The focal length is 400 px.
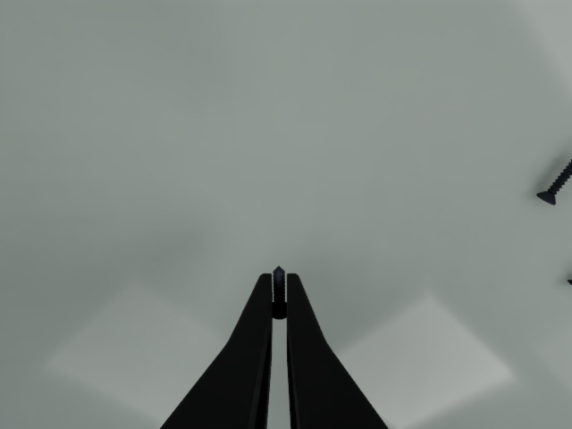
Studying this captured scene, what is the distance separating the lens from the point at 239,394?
7.3 centimetres

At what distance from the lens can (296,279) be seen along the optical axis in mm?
115

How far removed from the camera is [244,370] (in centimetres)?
7.9

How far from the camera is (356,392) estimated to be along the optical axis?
0.074 m

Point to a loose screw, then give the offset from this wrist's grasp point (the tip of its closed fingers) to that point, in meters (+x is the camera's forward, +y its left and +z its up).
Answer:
[563, 178], offset (0.020, -0.102, 0.035)

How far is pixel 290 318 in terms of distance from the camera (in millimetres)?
96

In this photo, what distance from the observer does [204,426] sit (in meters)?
0.067

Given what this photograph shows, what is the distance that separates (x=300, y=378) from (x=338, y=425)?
0.013m

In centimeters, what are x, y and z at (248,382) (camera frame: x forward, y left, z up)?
(7.6, 0.7, -3.2)

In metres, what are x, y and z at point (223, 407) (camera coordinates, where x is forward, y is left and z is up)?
(0.070, 0.011, -0.034)

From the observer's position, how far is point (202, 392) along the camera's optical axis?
74mm

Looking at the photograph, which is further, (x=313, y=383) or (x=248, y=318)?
(x=248, y=318)

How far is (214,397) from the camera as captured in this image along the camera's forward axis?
0.238 ft

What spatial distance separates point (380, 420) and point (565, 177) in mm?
123

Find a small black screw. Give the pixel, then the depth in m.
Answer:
[280,298], 0.120 m

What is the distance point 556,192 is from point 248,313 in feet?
0.403

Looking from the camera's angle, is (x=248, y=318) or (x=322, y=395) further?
(x=248, y=318)

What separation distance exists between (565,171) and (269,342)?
12.0 cm
